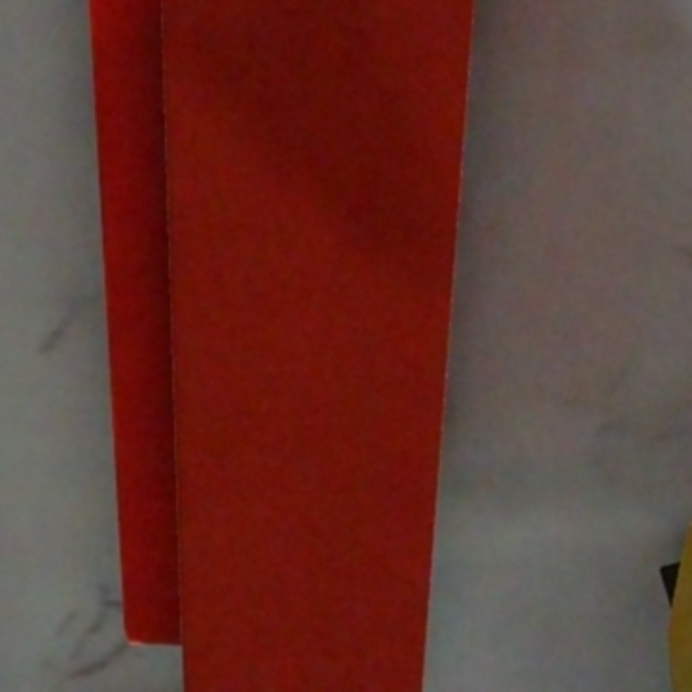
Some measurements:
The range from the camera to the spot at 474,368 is 5 in.
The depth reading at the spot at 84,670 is 6 in.
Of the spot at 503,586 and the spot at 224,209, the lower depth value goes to the spot at 224,209.
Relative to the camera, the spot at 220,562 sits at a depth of 4 in.
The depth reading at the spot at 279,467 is 4 in.
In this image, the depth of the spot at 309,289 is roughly 4 in.
